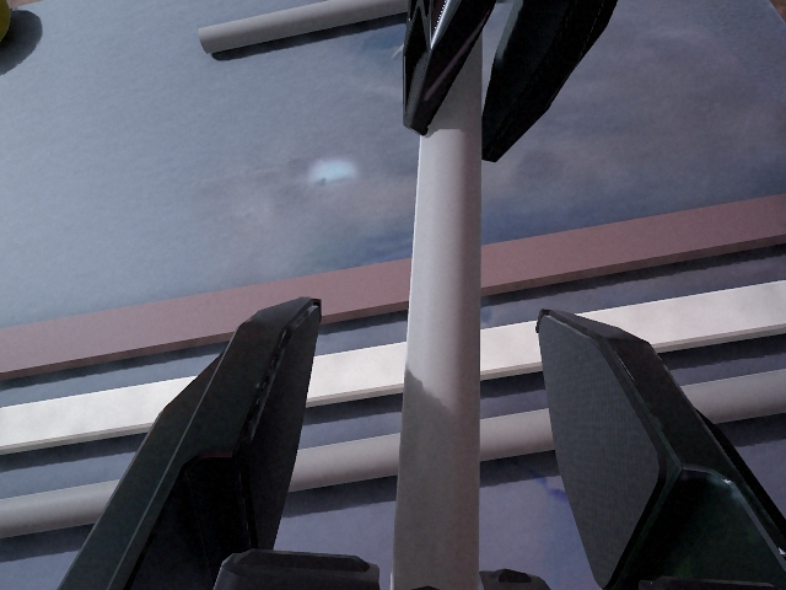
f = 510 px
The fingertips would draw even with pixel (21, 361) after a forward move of 9.6cm.
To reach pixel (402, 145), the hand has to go left.
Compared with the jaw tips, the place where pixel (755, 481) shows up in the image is lower.
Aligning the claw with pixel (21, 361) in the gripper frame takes 19.7cm left and 9.6cm down.
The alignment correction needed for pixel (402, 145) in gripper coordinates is 1.2cm left and 1.3cm down.
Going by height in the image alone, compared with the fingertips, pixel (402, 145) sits higher.
